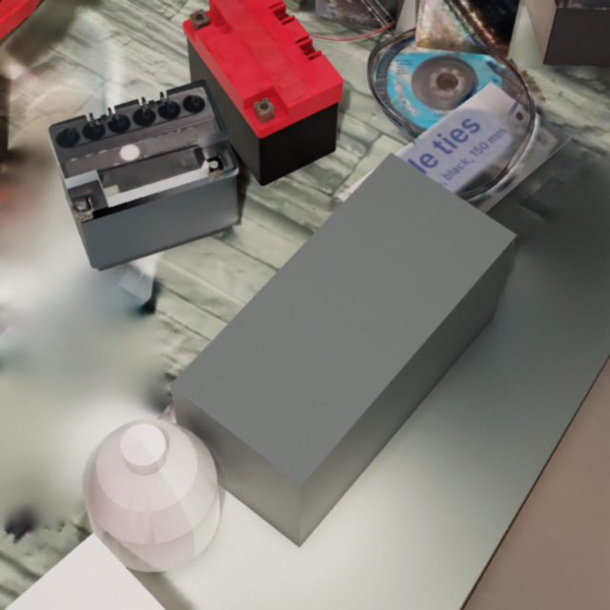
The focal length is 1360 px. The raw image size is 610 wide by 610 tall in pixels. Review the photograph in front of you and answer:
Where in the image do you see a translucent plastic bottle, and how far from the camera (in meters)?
[166,522], 0.799 meters

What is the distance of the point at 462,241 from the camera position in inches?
33.58

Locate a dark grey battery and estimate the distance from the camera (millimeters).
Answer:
(171, 169), 892 millimeters

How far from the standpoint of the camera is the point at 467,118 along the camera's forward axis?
1.026 metres

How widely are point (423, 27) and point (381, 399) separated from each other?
1.174 ft

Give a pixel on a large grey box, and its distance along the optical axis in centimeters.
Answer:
(409, 261), 84.5 centimeters

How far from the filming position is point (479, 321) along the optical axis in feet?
3.020

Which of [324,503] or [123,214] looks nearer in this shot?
[324,503]

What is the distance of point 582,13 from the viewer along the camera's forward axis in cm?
100.9

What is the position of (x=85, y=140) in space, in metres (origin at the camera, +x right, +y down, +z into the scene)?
(-0.146, -0.109, 0.902)

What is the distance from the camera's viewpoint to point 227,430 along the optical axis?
791 millimetres

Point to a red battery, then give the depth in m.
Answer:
(267,134), 0.945 m

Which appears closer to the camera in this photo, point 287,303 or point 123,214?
point 287,303

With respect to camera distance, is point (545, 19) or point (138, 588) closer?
point (138, 588)

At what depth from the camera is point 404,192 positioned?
870 mm

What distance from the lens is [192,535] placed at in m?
0.821

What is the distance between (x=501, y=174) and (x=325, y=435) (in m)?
0.303

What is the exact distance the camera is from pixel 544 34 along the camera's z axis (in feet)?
3.417

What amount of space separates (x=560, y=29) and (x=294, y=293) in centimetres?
34.0

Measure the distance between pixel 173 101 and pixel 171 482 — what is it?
273 mm

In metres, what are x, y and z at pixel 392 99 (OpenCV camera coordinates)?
(0.067, -0.157, 1.037)
